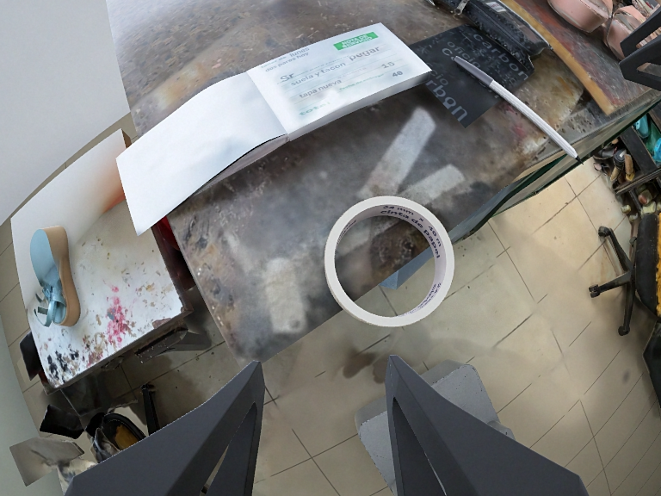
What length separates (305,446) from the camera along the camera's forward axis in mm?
1209

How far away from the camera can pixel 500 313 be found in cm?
133.5

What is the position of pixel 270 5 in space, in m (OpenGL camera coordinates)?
(-0.077, 0.311, -0.322)

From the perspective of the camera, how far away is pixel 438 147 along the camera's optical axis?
0.894 ft

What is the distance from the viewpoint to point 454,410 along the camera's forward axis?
2.45 inches

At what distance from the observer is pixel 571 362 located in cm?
126.8

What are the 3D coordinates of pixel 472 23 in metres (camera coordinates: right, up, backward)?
(0.186, 0.295, -0.318)

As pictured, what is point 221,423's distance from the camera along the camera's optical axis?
0.06m

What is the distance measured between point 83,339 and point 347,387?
1033 mm

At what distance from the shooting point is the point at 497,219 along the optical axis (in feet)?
4.72

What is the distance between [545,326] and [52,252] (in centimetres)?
191.7

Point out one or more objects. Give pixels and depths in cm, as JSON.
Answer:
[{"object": "wedge sandal", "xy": [52, 274], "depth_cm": 52.5}, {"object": "open white receipt book", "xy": [267, 93], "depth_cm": 27.4}, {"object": "black zipper pouch", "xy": [483, 12], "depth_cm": 28.9}, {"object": "office chair", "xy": [648, 239], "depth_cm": 100.7}, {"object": "white pen", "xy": [506, 94], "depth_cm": 27.9}]

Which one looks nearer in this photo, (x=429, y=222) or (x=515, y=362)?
(x=429, y=222)

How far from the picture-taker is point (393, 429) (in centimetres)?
8.8

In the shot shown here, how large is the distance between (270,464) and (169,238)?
1.10m

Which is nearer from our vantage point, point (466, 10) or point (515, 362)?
point (466, 10)

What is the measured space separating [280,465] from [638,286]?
183.2 centimetres

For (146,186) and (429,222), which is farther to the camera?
(146,186)
